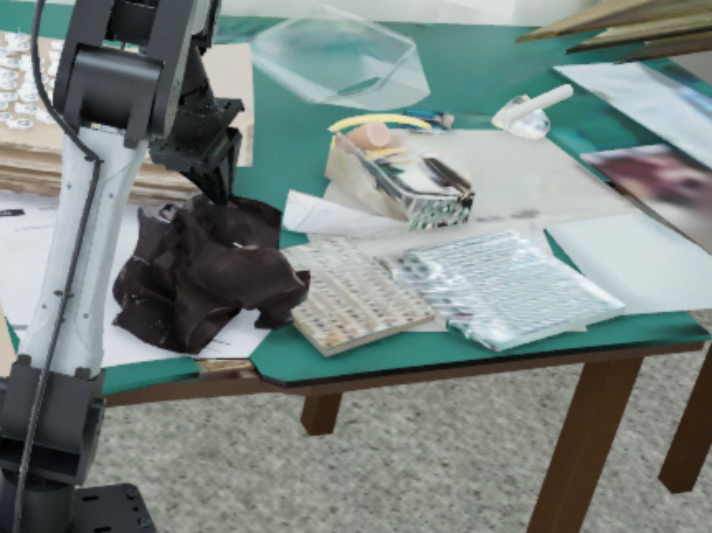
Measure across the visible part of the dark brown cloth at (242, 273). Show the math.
Physical span ≈ 21.8 cm
Edges: (119, 273), (310, 273)
Apparent span = 310 - 119 = 191 px
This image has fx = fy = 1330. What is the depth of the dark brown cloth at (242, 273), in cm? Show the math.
Distance = focal length * physical span / apparent span = 1330 * 21.8 / 191 = 151.8 cm
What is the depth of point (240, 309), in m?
1.459
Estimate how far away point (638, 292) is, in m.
1.689
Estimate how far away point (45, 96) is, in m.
0.991
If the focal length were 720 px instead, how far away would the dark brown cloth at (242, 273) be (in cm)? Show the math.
Distance = focal length * physical span / apparent span = 720 * 21.8 / 191 = 82.2 cm
